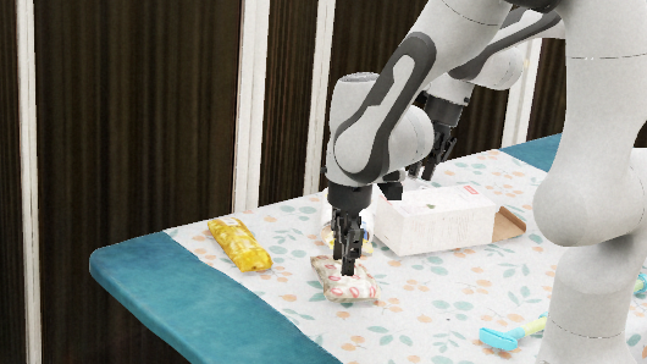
[request] How far away does the golden yellow package near <255, 259> sit from the point where this was shot? No need to be exact.
[reply] 6ft
[request] distance camera the white box near <460, 204>
No need to be exact.
[reply] 7ft
[request] Which of the point at <448, 338> and the point at <361, 66> is at the front, depth-wise?
[reply] the point at <448, 338>
[request] the depth at the point at <281, 336>? No need to be exact.
[reply] 6ft
[request] For this image, is the pale gold package near <331, 273> less than 3ft away from the camera? Answer yes or no.
[reply] no
[request] What distance separates the point at <347, 216> from the camera? No need to be exact.
[reply] 6ft
[request] At what distance from the camera does the point at <425, 247> appear? No need to be exact.
[reply] 7ft
